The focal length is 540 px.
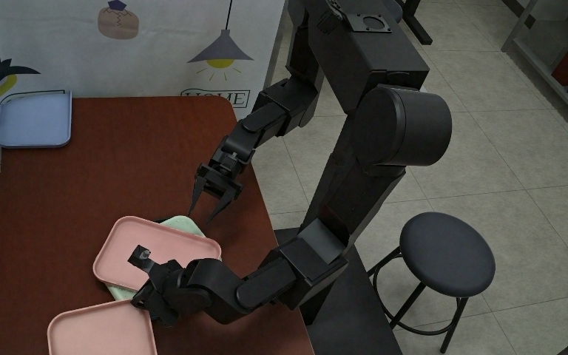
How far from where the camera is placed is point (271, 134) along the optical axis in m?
1.28

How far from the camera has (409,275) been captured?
222.9cm

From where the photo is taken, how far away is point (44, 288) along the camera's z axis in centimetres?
106.7

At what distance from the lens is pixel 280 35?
1.55 meters

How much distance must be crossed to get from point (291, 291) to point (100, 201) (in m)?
0.52

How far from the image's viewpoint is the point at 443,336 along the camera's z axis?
2.06 meters

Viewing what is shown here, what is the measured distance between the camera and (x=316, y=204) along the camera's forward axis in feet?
4.59

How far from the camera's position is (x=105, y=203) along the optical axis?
123.5 centimetres

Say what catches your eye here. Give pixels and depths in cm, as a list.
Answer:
- blue tray [46, 125]: 135.4 cm
- stool [440, 267]: 168.4 cm

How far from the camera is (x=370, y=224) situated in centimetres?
237.2

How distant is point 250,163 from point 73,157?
0.44m

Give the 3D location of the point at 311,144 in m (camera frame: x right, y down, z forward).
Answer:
(0.136, -0.162, 2.644)

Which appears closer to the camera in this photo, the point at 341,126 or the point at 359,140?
the point at 359,140

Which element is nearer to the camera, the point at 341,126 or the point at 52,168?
the point at 52,168

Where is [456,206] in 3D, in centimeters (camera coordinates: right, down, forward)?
(82.5, 14.0, 256.9)

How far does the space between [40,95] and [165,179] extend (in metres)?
0.43

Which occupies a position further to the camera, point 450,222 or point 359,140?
point 450,222

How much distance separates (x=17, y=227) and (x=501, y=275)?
1.95 m
